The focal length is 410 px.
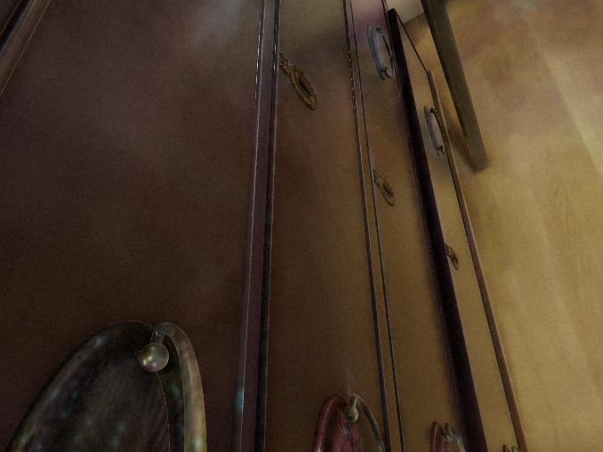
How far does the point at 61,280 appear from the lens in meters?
0.098

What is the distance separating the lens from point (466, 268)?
567 mm

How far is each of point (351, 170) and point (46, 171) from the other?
0.827 feet

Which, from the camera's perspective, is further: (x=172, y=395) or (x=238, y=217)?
(x=238, y=217)

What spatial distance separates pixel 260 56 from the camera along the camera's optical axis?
0.232m

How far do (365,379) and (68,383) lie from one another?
18.3 cm

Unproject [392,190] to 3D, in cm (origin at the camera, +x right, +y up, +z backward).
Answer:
(9.1, 3.4, -42.2)

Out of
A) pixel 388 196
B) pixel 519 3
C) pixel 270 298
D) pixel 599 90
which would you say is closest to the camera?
pixel 270 298

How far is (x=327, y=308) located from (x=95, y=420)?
0.151 meters

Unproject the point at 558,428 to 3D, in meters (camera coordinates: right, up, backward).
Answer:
(0.388, -0.309, -0.626)

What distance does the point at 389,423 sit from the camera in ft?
0.811

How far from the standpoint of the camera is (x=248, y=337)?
0.531ft

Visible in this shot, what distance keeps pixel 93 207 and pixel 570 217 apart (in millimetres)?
840

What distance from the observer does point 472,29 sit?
109.8 centimetres

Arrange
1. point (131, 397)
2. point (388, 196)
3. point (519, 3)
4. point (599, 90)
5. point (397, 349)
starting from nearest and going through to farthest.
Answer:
point (131, 397)
point (397, 349)
point (388, 196)
point (599, 90)
point (519, 3)

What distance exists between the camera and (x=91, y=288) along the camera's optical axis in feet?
0.340

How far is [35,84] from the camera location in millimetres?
110

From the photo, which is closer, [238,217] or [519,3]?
[238,217]

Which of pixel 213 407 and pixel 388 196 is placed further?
pixel 388 196

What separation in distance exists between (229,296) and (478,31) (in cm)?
116.5

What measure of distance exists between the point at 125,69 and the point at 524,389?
75.1cm

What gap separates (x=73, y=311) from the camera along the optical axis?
0.098 metres

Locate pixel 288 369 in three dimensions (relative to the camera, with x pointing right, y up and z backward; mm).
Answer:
(-6, -64, -180)
